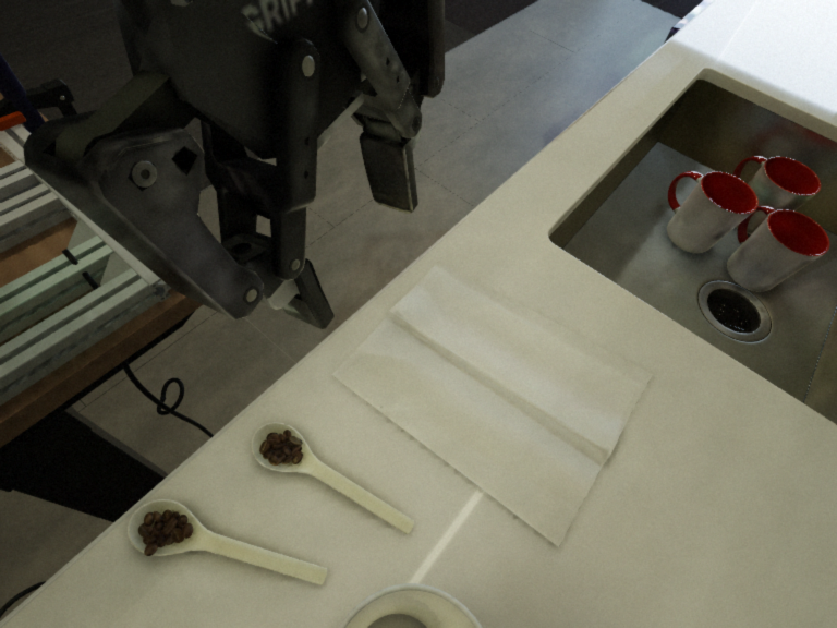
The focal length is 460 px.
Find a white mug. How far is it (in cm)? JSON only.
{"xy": [723, 198], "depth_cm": 77.8}
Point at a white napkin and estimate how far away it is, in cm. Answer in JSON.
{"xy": [425, 367], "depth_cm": 43.4}
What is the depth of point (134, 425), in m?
1.210
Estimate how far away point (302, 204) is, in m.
0.134
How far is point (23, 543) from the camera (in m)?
1.045
